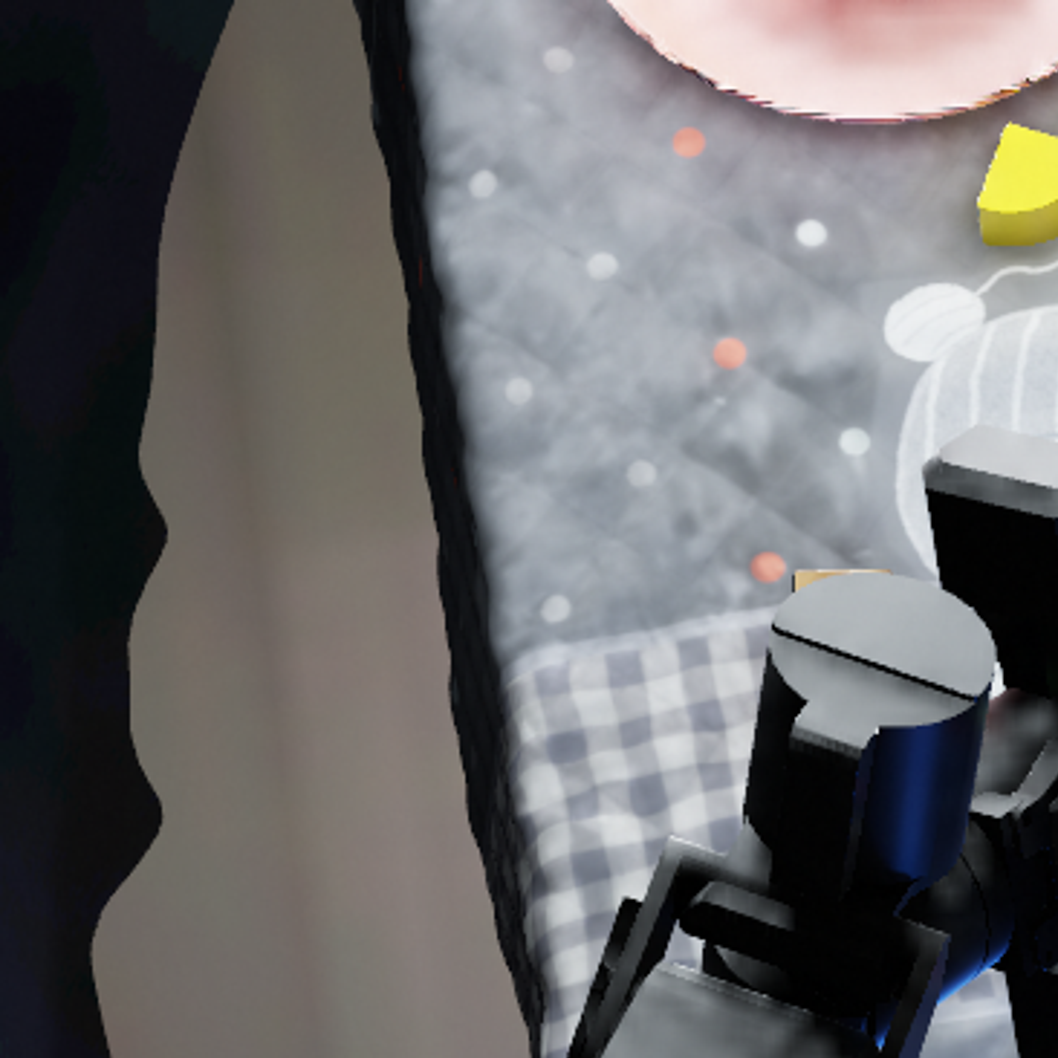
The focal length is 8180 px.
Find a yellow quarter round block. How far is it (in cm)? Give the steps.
Location: (1047, 189)
Opposite edges: (1025, 245), (1056, 139)
Size in the image = sqrt((1056 - 1025)^2 + (245 - 139)^2) = 110 px
Real size: about 3.5 cm
Distance from the camera = focal length * real size / size in the image = 8180 * 3.5 / 110 = 260.3 cm
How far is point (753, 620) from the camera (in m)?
2.406
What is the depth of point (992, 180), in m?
2.420
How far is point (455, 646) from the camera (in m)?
2.529
